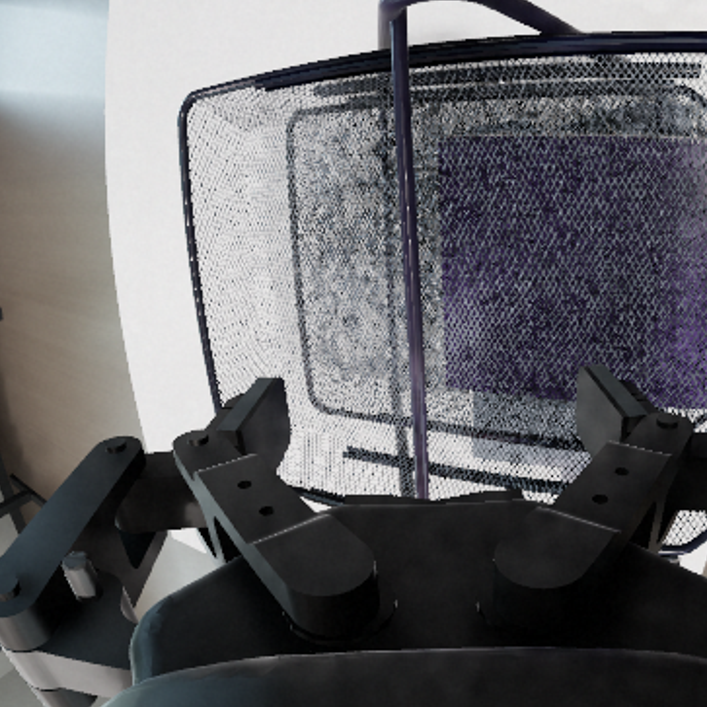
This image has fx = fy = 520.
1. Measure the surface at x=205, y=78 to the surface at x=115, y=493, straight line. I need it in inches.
22.1
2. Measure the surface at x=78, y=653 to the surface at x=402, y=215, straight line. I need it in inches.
7.4
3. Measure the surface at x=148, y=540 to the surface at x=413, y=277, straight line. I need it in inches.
5.9
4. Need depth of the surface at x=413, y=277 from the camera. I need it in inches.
8.4
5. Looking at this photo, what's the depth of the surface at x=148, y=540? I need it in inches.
4.2
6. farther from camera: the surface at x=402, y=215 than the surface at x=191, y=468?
yes
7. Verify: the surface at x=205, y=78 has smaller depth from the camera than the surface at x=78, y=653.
no
